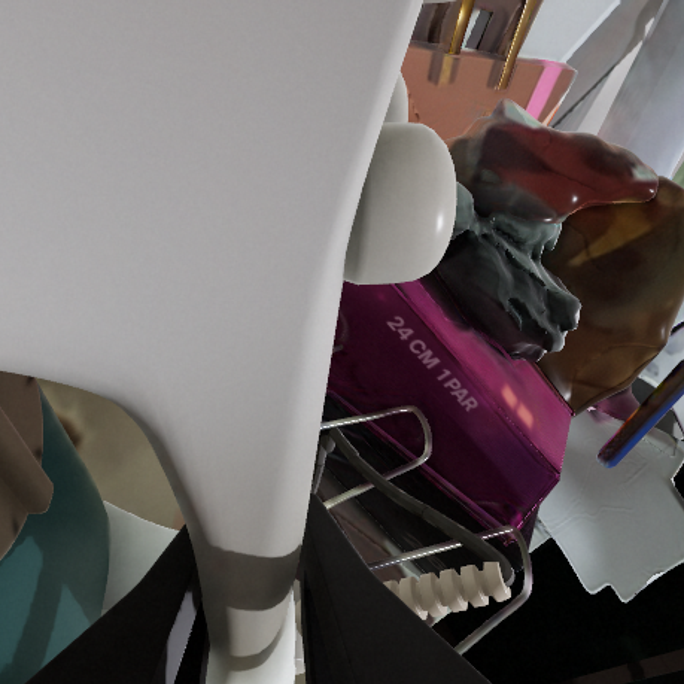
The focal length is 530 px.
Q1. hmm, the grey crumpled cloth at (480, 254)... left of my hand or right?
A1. right

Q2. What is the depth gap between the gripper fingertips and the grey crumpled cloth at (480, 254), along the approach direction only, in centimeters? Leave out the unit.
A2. 30.2

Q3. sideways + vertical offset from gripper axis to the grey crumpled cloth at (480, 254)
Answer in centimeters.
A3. right 15.8, down 3.0

